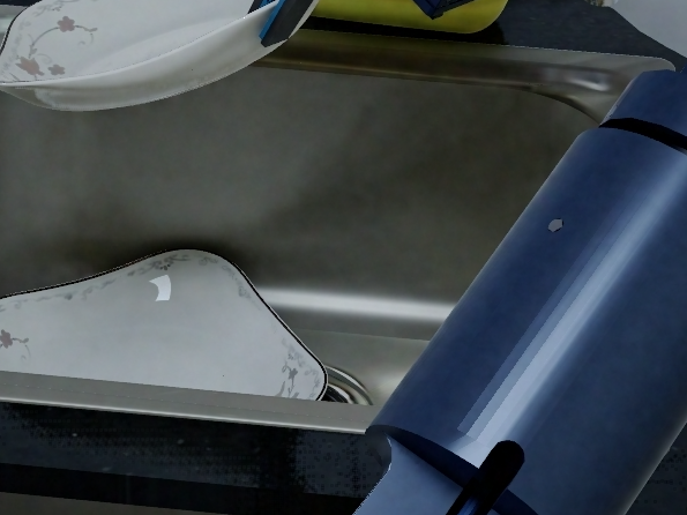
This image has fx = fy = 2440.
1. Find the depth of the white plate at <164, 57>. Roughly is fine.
approx. 4 feet
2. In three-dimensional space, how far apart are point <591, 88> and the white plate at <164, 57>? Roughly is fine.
approx. 1 foot
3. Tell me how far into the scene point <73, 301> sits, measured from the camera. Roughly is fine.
approx. 5 feet
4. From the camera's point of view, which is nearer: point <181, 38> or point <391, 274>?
point <181, 38>
